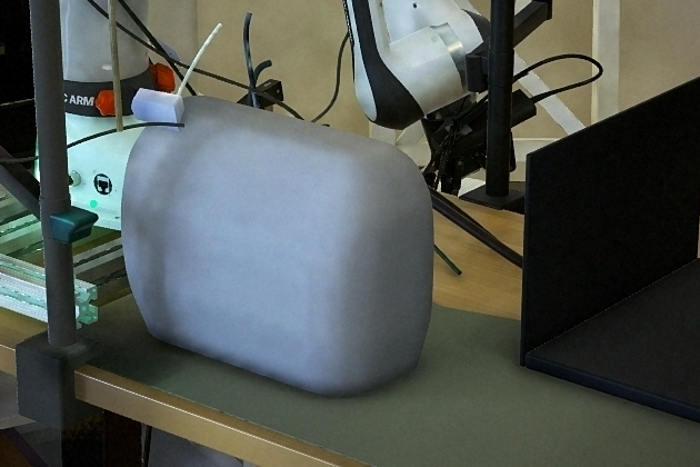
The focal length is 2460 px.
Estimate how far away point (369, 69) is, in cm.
292.1
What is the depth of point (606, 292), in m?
2.458
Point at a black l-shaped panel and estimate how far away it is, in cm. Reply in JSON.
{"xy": [660, 335], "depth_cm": 240.3}
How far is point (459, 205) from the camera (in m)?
2.776
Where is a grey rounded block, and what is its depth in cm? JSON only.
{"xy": [277, 240], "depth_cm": 227.0}
